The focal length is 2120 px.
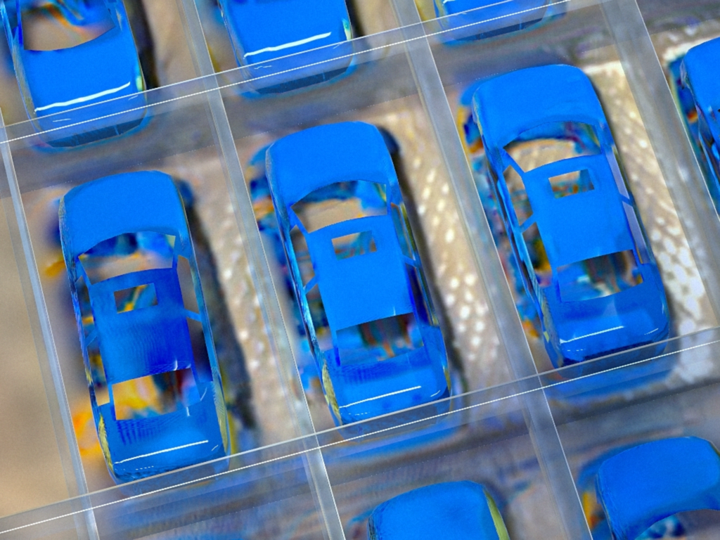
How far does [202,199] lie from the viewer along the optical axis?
2.696 ft

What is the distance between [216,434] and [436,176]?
14.1 centimetres

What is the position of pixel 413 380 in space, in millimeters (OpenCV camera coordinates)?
(19, 40, 761)

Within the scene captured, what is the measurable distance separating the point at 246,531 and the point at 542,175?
0.170 meters

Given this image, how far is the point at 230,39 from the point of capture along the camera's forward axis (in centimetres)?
83.2

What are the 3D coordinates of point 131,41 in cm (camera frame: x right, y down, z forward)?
(-8.9, -8.9, 82.9)

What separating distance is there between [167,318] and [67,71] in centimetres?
11.9

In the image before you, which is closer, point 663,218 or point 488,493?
point 488,493

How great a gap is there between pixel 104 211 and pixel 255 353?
7.8 centimetres

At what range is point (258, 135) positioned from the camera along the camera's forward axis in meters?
0.833

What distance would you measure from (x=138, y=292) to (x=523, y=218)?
0.491 feet

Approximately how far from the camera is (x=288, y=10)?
2.725 feet

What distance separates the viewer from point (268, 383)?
78.9cm

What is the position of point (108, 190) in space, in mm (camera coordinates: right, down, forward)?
(-95, -30, 803)

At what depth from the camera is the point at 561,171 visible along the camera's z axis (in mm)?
785

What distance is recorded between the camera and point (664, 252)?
0.807m

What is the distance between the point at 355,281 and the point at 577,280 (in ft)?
0.298

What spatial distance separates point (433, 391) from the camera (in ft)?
2.496

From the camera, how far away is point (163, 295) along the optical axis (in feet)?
2.523

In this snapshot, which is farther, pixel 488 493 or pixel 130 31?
pixel 130 31

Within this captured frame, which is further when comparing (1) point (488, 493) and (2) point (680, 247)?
(2) point (680, 247)
